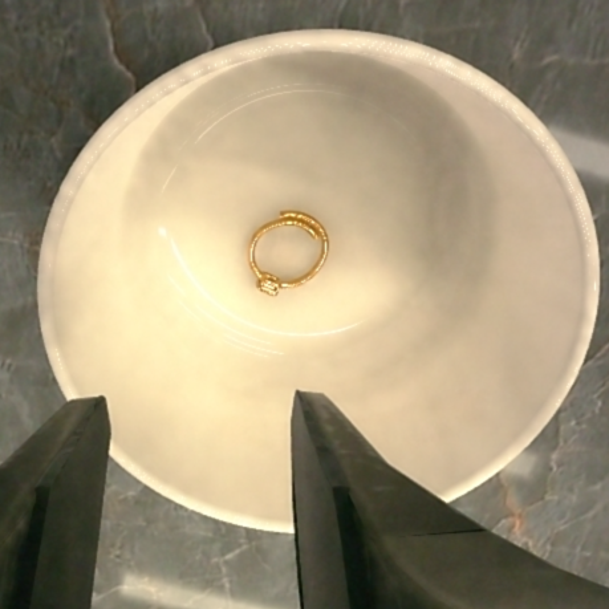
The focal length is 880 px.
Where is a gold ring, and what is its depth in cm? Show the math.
Position in the image: (295, 218)
Endpoints: (256, 276), (322, 224)
Span in the image = √((322 - 256)² + (276 - 224)²) = 84 px
Real span ≈ 2.2 cm
Depth = focal length · real span / span in the image = 880 · 2.2 / 84 = 23.0 cm
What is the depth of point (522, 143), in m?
0.17
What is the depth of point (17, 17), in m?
0.22
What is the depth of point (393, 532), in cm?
8.8
